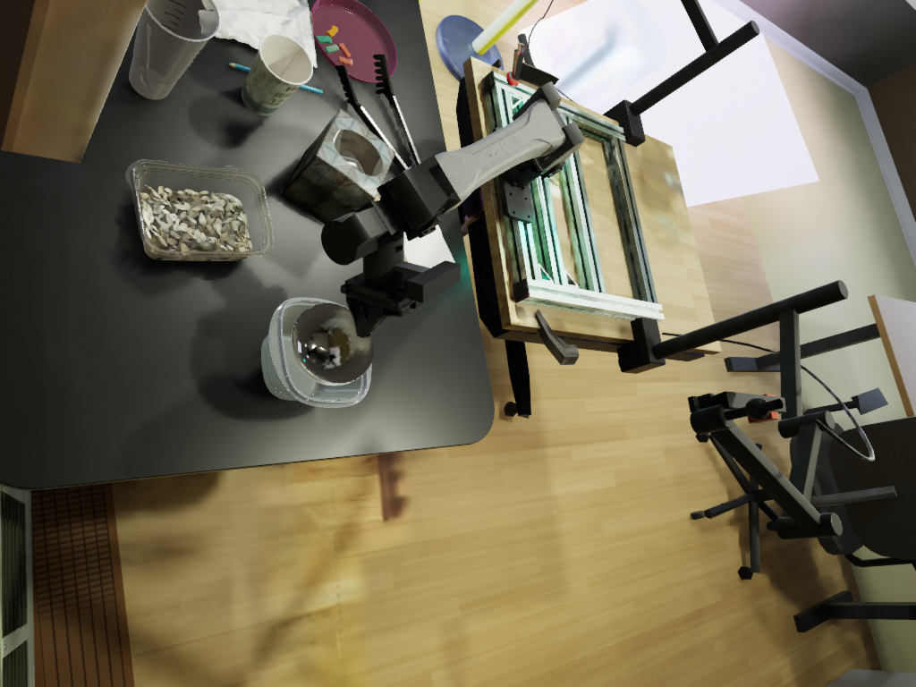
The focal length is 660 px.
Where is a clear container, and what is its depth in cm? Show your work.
Pixel: (212, 177)
Opposite edges: (135, 210), (268, 210)
Apparent span = 268 − 135 = 133 px
True span ≈ 18.5 cm
Depth = focal length × true span ÷ apparent span = 660 × 18.5 ÷ 133 = 91.8 cm
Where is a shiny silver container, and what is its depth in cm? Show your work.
Pixel: (326, 325)
Opposite edges: (301, 314), (359, 377)
Apparent span = √((359 − 301)² + (377 − 314)²) = 86 px
True span ≈ 12.3 cm
Depth = focal length × true span ÷ apparent span = 660 × 12.3 ÷ 86 = 94.4 cm
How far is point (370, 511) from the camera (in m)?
1.841
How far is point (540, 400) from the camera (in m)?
2.388
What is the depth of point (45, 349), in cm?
81.4
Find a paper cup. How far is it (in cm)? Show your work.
Pixel: (275, 86)
Opposite edges: (264, 115), (293, 39)
Apparent span = √((293 − 264)² + (115 − 39)²) = 81 px
True span ≈ 13.0 cm
Depth = focal length × true span ÷ apparent span = 660 × 13.0 ÷ 81 = 105.9 cm
